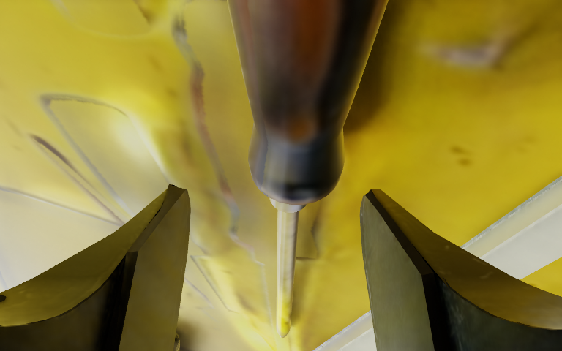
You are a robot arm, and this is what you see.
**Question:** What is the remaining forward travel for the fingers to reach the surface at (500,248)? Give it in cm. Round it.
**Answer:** 1 centimetre

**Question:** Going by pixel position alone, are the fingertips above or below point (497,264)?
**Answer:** Above

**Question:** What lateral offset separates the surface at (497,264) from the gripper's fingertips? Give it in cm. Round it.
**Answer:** 9 centimetres right

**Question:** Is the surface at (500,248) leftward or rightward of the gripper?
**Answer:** Right

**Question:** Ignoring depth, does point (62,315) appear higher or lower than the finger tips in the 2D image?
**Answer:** Lower

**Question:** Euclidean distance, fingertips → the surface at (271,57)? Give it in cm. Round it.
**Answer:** 4 centimetres

